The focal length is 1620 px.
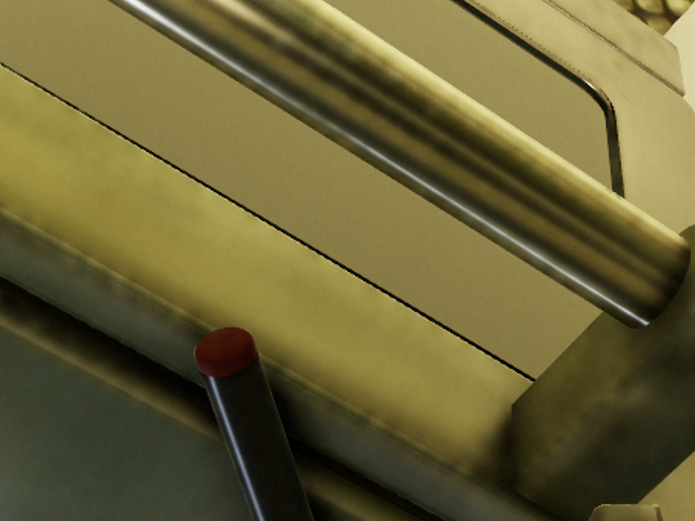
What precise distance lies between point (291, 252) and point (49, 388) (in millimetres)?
45

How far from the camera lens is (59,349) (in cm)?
23.8

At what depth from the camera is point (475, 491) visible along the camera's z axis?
249 mm

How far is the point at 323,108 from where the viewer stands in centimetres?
22.3

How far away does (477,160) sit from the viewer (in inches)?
8.94

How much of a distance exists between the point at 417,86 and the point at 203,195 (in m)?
0.05

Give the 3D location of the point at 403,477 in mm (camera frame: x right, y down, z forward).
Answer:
(9, 33, 248)

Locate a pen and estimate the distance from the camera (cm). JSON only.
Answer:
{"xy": [272, 507], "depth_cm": 24.0}

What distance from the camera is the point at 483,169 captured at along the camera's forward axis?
228mm

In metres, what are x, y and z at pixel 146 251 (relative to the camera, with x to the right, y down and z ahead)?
(-0.029, -0.001, 0.240)

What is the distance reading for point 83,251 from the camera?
0.23m

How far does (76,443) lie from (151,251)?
32 mm

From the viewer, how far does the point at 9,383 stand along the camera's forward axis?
0.24 meters

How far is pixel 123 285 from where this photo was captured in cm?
23.2
